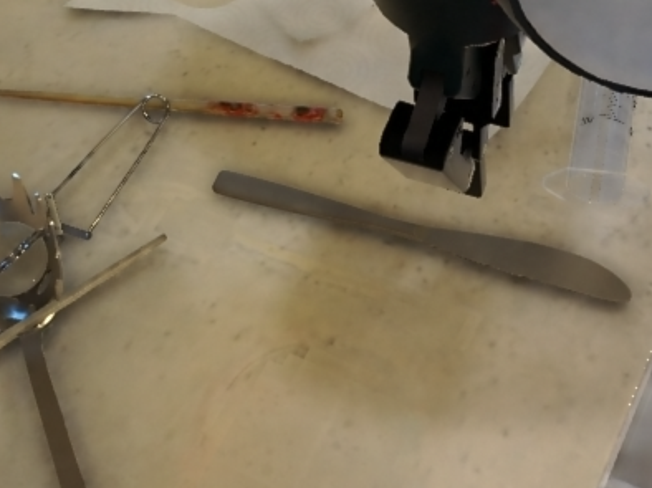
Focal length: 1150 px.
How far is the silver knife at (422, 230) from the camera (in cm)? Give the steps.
Real size ≈ 22.3 cm
Endpoints: (218, 174), (628, 287)
Size in the image = √((628 − 218)² + (287 − 174)²) = 425 px
Depth = focal length × real size / size in the image = 1150 × 22.3 / 425 = 60.3 cm
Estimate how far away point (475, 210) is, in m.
0.603
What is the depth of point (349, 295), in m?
0.589
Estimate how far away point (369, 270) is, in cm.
59.5
